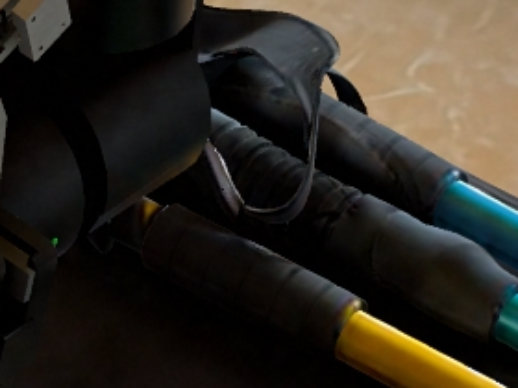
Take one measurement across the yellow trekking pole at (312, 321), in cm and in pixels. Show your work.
Actual span ≈ 2.3 cm
Edges: (300, 348), (332, 283)
Span in the image = √((332 − 300)² + (348 − 283)²) = 72 px
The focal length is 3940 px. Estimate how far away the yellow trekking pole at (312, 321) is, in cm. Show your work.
Distance = focal length × actual span ÷ span in the image = 3940 × 2.3 ÷ 72 = 125.9 cm
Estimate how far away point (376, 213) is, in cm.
130.2
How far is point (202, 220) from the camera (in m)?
1.296
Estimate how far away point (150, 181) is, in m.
1.116
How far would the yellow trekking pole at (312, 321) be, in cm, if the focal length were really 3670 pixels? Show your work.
Distance = focal length × actual span ÷ span in the image = 3670 × 2.3 ÷ 72 = 117.2 cm
